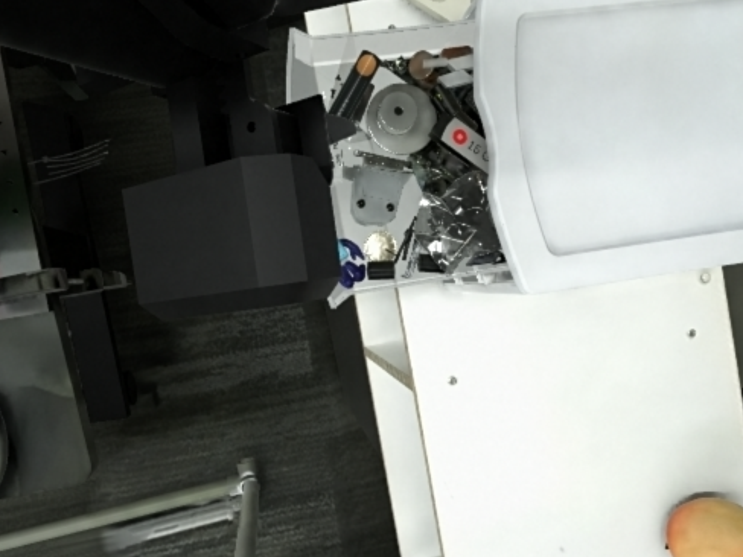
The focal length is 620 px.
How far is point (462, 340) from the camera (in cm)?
53.0
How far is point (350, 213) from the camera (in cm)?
39.6
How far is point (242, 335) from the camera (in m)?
1.340
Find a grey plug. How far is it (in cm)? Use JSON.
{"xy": [385, 190], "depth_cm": 38.9}
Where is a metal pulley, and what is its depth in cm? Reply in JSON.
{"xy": [407, 108], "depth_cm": 38.7}
